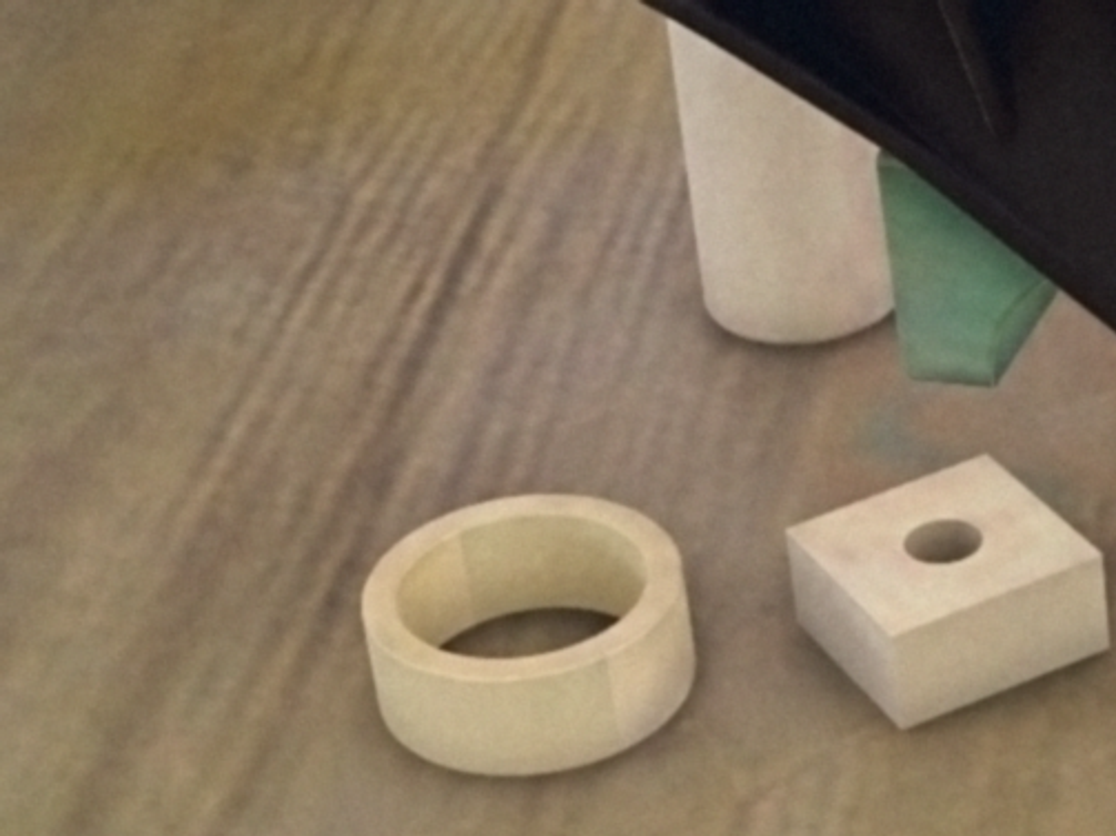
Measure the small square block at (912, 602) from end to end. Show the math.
True span ≈ 3.6 cm
Opposite edges: (816, 640), (1080, 536)
Apparent span = sqrt((1080 - 816)^2 + (640 - 536)^2) = 284 px
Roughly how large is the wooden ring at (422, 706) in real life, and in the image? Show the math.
True span ≈ 4.0 cm
Opposite edges: (370, 664), (687, 606)
Apparent span = sqrt((687 - 370)^2 + (664 - 606)^2) = 322 px
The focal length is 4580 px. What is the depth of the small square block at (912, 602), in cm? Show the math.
Distance = focal length * true span / apparent span = 4580 * 3.6 / 284 = 58.1 cm
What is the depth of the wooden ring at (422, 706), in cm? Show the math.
Distance = focal length * true span / apparent span = 4580 * 4.0 / 322 = 56.9 cm
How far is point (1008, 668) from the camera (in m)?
0.56
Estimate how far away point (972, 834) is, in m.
0.54
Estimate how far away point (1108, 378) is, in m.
0.62
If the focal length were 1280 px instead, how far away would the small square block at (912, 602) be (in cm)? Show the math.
Distance = focal length * true span / apparent span = 1280 * 3.6 / 284 = 16.2 cm
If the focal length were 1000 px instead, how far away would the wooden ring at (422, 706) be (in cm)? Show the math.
Distance = focal length * true span / apparent span = 1000 * 4.0 / 322 = 12.4 cm
